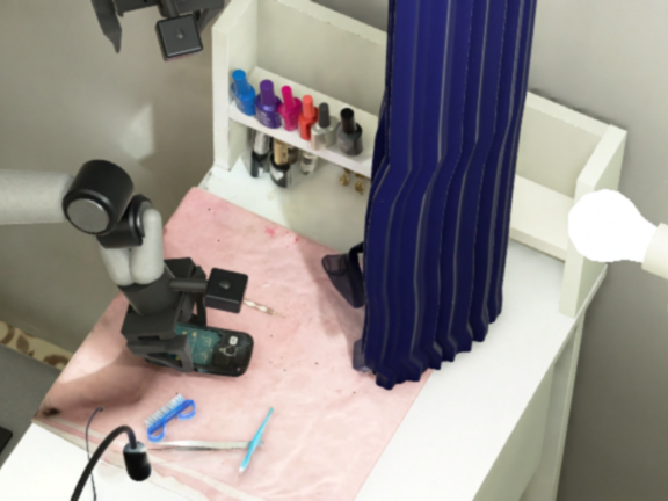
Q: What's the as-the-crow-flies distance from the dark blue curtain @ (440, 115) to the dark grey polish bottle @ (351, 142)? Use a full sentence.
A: The distance of the dark blue curtain @ (440, 115) from the dark grey polish bottle @ (351, 142) is about 0.4 m.
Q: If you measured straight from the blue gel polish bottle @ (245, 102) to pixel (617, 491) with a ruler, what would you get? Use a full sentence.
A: The real-world distance between the blue gel polish bottle @ (245, 102) and pixel (617, 491) is approximately 0.8 m.
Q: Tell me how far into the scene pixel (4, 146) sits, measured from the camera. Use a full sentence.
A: Along the camera's viewing axis, pixel (4, 146) is 3.8 m out.
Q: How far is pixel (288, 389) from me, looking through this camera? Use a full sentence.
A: Pixel (288, 389) is at a depth of 3.2 m.
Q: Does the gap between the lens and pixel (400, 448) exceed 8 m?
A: No.
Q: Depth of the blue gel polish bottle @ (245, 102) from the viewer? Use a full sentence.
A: In camera coordinates, the blue gel polish bottle @ (245, 102) has a depth of 3.2 m.
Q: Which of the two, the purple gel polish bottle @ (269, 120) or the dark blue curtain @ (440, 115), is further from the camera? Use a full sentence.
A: Between the purple gel polish bottle @ (269, 120) and the dark blue curtain @ (440, 115), the greater distance from the camera belongs to the purple gel polish bottle.
